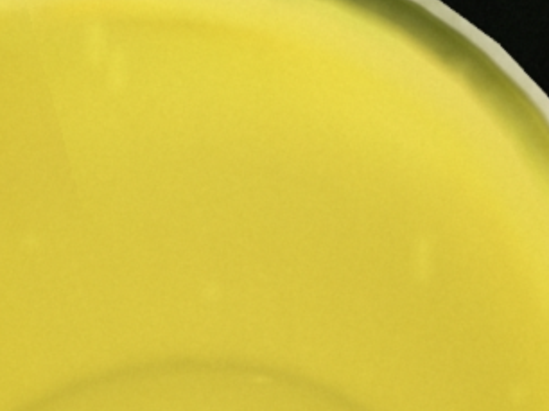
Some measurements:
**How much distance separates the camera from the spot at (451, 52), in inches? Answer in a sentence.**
Looking through the camera, the spot at (451, 52) is about 1.8 in away.

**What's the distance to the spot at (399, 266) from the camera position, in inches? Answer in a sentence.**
The z-distance from the camera to the spot at (399, 266) is 2.3 in.

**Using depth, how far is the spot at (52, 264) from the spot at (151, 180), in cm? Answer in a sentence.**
The segment joining the spot at (52, 264) and the spot at (151, 180) has a length of 0.7 cm.

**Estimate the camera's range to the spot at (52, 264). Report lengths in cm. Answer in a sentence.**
The camera sees the spot at (52, 264) at a depth of 6.5 cm.

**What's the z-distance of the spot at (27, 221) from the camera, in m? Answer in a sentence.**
The spot at (27, 221) is at a depth of 0.062 m.

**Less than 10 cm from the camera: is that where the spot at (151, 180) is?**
Yep.

